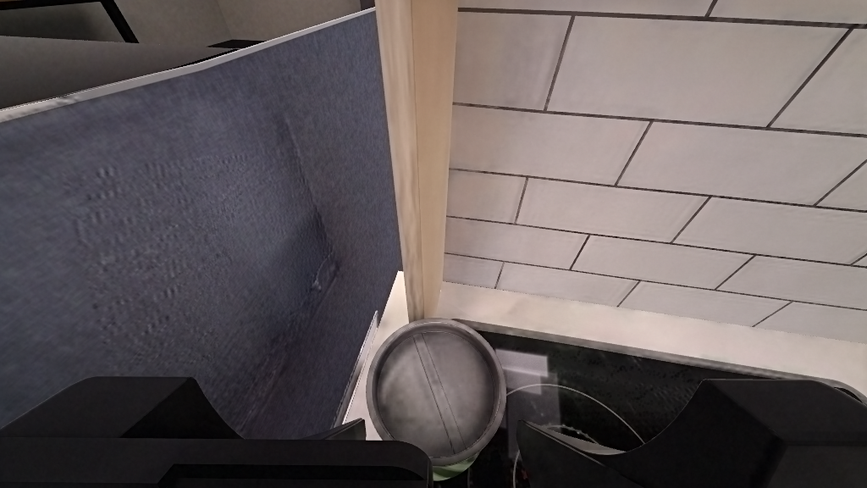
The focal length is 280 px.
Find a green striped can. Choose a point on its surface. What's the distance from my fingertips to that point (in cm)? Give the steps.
Where the fingertips would meet: pixel (440, 426), depth ≈ 13.9 cm
Green striped can: pixel (433, 385), depth ≈ 13.9 cm
Forward = object depth − fingertip depth = 13.9 − 13.9 = 0.0 cm
Right of the fingertips ≈ -0.4 cm
Down from the fingertips ≈ -2.0 cm
Total distance = √(forward² + right² + down²) = √(0.0² + (-0.4)² + (-2.0)²) = 2.0 cm
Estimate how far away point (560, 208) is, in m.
0.178
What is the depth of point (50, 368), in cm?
15.3
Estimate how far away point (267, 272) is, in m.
0.305
